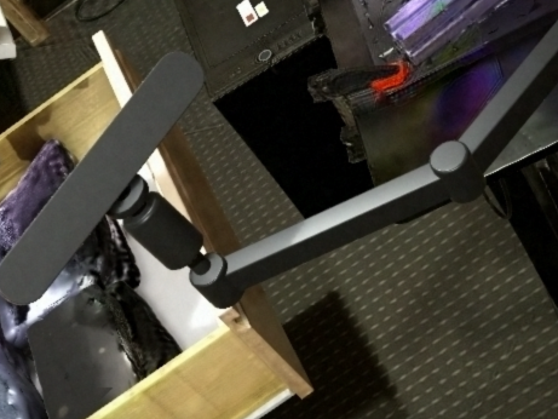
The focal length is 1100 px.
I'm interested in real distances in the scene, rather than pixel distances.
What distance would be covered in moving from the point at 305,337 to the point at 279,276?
0.168 meters

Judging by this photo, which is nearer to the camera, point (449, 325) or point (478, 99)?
point (478, 99)

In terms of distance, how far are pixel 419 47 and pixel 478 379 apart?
0.799 m

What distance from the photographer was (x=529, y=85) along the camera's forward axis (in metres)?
0.635

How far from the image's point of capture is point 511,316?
187.8 cm

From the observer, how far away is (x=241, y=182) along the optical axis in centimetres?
239.4

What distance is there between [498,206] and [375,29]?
2.705 feet

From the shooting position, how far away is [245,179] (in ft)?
7.852

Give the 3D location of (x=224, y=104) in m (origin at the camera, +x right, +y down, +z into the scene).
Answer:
(-0.092, -0.178, 1.864)

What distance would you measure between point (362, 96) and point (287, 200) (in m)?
1.053

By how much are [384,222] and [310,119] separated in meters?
1.300

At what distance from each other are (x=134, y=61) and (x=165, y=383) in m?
1.755

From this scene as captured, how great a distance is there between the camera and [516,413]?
5.807ft

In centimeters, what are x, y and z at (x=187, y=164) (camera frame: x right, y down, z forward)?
(-12.8, -6.3, 152.6)

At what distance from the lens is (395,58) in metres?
1.239

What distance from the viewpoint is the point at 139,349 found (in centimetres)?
140.2

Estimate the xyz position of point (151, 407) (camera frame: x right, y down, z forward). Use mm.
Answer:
(-143, 223, 1234)

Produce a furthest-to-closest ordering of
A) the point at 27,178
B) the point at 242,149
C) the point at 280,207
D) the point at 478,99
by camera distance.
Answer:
1. the point at 242,149
2. the point at 280,207
3. the point at 27,178
4. the point at 478,99

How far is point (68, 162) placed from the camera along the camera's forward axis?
5.405 ft

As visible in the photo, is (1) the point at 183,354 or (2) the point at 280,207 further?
(2) the point at 280,207

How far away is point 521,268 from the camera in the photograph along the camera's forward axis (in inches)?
75.82

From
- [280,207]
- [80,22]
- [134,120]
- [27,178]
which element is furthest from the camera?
[80,22]
